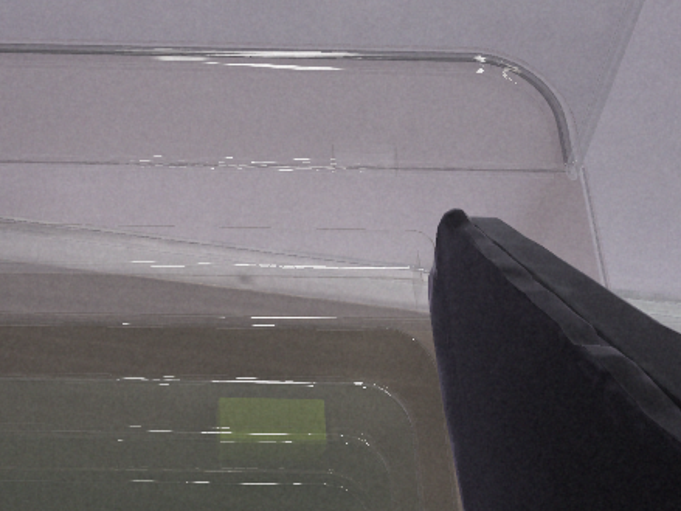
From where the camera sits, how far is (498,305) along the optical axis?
13.3 centimetres

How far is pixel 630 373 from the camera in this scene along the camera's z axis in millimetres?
107

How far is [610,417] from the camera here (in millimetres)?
107

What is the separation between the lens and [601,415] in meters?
0.109

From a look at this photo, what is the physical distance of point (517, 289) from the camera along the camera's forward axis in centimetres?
12.7

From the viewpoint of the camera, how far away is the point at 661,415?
100mm

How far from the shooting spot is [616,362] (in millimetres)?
108
